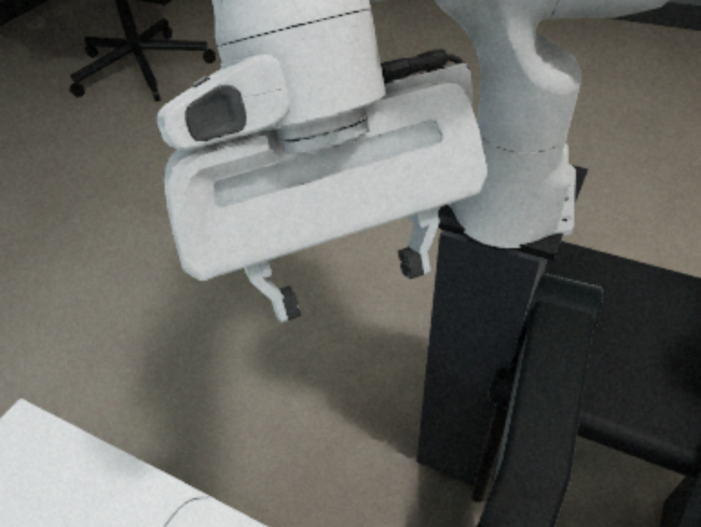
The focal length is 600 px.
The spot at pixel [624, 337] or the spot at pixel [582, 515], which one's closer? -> the spot at pixel [624, 337]
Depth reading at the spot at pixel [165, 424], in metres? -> 1.42m
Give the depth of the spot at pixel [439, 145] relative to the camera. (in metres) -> 0.37m
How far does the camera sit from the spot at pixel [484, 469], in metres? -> 1.16m
